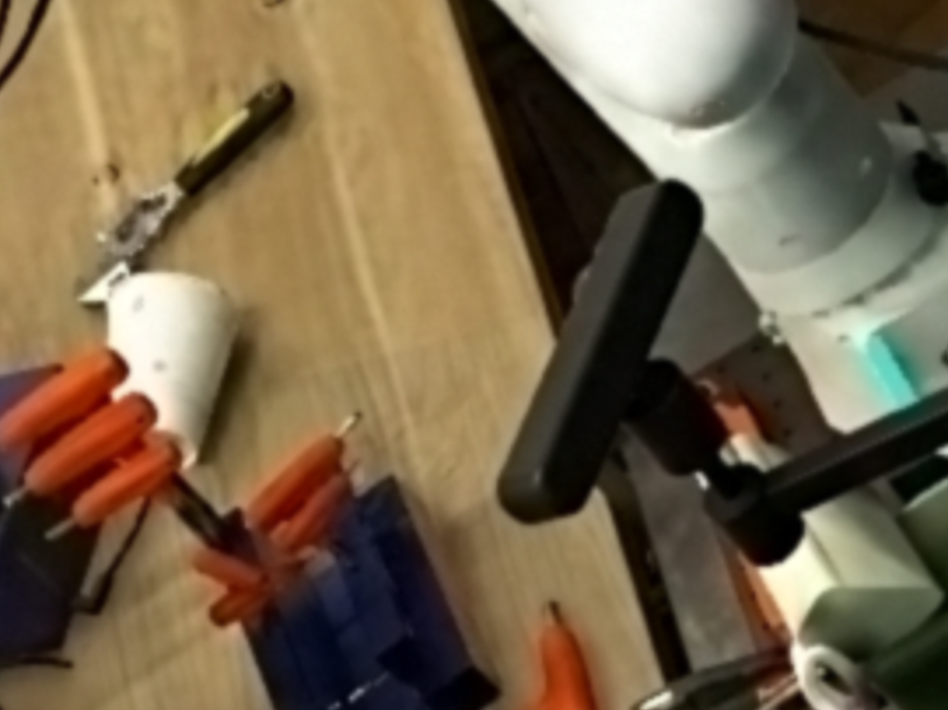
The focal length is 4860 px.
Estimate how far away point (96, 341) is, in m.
3.307
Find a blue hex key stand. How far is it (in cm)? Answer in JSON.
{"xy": [383, 659], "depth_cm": 285.5}
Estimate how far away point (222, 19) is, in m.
3.476
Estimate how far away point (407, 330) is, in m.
3.156
